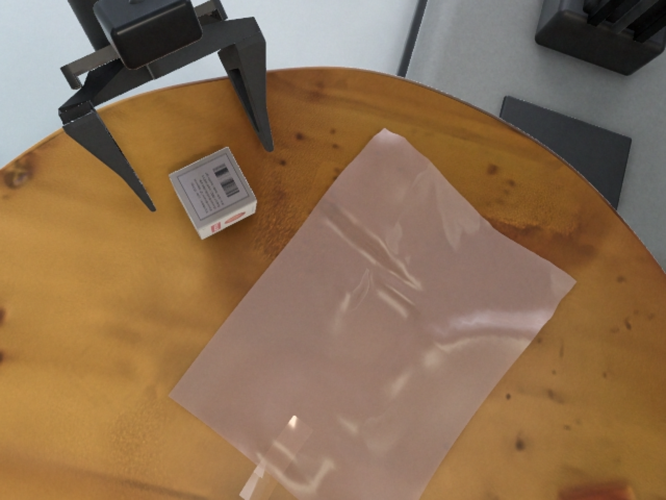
How far does the pink plastic sheet at pixel (351, 308) sit from the surface at (110, 424)? Give it in millimeters. Tell me briefly.
=> Approximately 185 mm.
Which is nearer in depth, the small white box at pixel (223, 203) or the surface at (393, 47)? Answer in a sentence.
=> The small white box at pixel (223, 203) sits closer.
Give me the range from the camera to the clear tape strip at pixel (260, 491). Give it in millimeters. Tell me briefly.
=> Looks like 425 mm.
